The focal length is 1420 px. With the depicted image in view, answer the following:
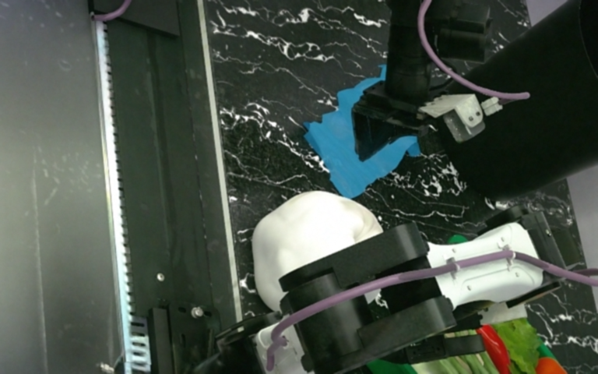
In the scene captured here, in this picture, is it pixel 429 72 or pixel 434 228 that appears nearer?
pixel 429 72

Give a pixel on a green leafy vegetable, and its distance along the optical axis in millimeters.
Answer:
(511, 338), 1793 millimeters

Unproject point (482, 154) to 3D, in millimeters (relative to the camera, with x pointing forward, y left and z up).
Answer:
(1950, -252, 44)

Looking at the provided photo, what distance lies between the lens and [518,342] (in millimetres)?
1798

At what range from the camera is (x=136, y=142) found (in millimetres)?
1580

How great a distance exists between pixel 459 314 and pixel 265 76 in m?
0.488

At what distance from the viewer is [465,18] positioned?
5.579 feet

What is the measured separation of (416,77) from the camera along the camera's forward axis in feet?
5.735

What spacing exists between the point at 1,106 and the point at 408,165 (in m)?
0.642

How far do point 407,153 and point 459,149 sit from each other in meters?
0.086

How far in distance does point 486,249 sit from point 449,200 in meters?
0.716

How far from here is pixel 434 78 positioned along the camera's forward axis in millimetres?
2044

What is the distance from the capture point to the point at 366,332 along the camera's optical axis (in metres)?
1.143

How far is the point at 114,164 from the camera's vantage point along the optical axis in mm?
1549

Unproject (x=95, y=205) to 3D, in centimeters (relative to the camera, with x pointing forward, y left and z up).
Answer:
(150.7, 21.6, -1.9)

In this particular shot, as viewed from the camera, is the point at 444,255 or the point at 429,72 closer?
the point at 444,255

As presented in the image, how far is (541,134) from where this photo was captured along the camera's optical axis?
1882mm

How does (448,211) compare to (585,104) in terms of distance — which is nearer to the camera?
(585,104)
